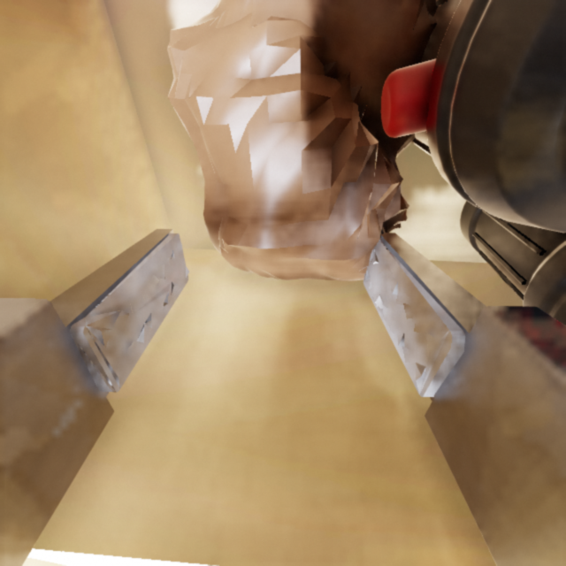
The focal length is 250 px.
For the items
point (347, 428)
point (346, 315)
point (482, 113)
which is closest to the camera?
point (482, 113)

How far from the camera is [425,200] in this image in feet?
0.28

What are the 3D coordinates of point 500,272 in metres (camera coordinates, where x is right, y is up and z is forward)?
(0.067, 0.003, 0.077)

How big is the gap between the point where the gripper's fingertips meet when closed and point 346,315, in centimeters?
2.8

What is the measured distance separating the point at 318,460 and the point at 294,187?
5.5 centimetres

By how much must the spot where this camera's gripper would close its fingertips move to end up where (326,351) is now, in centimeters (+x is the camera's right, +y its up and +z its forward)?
(1.4, -2.5, -0.6)

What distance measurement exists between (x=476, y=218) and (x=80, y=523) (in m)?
0.12

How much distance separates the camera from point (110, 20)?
2.46 inches

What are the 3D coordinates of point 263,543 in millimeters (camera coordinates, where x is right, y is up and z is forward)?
(-3, -41, 39)

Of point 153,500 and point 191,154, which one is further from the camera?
point 191,154

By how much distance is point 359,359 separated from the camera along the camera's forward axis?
6.5 cm

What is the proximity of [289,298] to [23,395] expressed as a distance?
0.06 m

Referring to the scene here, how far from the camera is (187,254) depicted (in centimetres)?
10.1

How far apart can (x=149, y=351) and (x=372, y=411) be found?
0.06m

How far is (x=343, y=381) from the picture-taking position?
60 millimetres

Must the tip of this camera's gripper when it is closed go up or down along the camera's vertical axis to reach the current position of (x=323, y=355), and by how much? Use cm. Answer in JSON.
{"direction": "down", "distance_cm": 2.6}

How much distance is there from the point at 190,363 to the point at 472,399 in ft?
0.19

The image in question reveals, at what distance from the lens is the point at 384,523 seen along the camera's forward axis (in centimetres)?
4.1

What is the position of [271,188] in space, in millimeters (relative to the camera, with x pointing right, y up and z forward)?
(-3, 21, 55)

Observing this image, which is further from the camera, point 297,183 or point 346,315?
point 346,315

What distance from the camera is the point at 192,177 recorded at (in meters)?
0.09

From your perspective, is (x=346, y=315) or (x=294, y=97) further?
(x=346, y=315)

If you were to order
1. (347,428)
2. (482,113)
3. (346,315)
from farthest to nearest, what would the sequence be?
1. (346,315)
2. (347,428)
3. (482,113)

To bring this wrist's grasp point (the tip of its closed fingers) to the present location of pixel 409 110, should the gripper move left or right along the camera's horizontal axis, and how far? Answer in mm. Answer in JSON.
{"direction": "right", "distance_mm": 21}

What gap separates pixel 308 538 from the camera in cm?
4.0

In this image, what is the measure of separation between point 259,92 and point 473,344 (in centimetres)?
5.5

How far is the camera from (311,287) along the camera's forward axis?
3.41 inches
